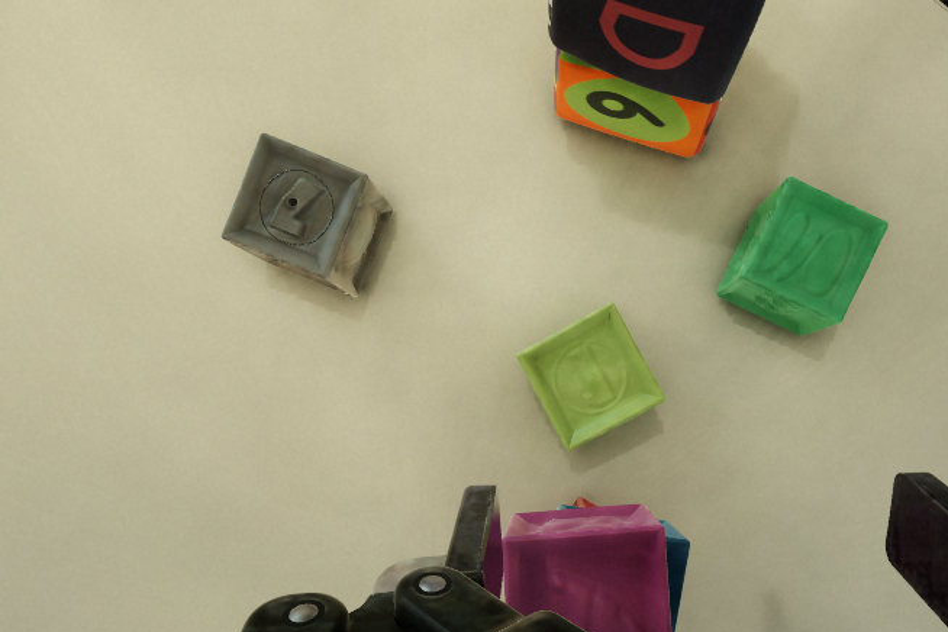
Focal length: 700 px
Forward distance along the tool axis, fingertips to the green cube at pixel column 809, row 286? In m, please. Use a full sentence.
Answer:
Measured along the approach axis, the fingertips are short of the green cube at pixel column 809, row 286 by 0.189 m.
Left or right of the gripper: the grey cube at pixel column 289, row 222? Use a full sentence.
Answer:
In this image, the grey cube at pixel column 289, row 222 sits on the gripper's left.
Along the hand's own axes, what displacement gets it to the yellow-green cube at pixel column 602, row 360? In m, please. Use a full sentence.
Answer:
In gripper coordinates, the offset from the fingertips to the yellow-green cube at pixel column 602, row 360 is 0.007 m to the left, 0.012 m down and 0.179 m forward.
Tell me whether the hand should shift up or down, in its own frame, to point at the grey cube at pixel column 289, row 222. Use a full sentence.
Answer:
To aim directly at the grey cube at pixel column 289, row 222, the end effector must shift, in its own frame, up.
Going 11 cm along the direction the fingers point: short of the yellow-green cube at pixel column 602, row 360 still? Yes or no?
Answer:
yes
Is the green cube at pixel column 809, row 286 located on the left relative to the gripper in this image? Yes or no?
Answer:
no
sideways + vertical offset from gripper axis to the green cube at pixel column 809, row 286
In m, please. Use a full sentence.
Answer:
To center the green cube at pixel column 809, row 286 on the tool axis, the gripper moves 0.094 m to the right and 0.022 m up.
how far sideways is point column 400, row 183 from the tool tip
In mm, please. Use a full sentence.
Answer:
Seen from the wrist camera, point column 400, row 183 is offset from the fingertips by 115 mm to the left.
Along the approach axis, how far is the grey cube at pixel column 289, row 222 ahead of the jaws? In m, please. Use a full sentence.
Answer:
Along the tool axis, the grey cube at pixel column 289, row 222 sits beyond the tool tip by 0.201 m.
